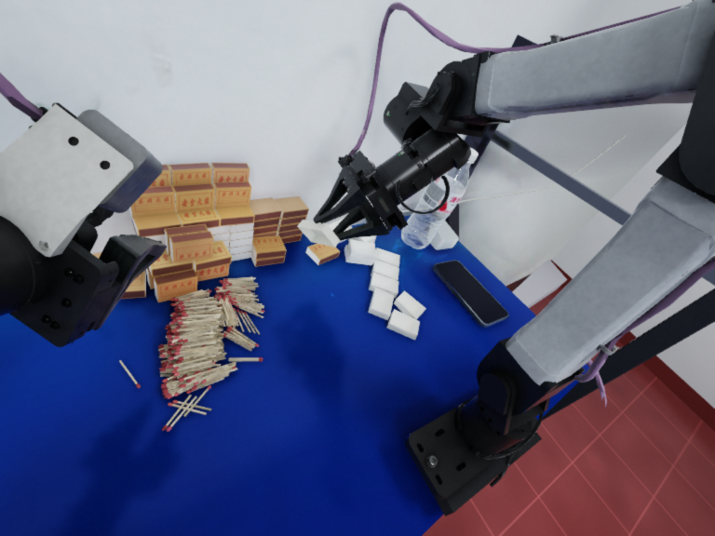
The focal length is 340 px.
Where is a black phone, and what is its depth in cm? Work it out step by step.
Location: (467, 288)
Edge pixels: (440, 262), (497, 322)
Span in the image = √((497 − 440)² + (322 − 262)²) = 83 px
Real span ≈ 16.1 cm
Depth = focal length × real span ÷ span in the image = 340 × 16.1 ÷ 83 = 66.0 cm
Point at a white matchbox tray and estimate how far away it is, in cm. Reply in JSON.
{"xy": [315, 231], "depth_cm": 48.3}
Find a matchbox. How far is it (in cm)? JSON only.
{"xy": [166, 287], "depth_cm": 44.1}
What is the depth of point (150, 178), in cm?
20.6
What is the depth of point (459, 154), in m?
0.415
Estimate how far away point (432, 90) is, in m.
0.374
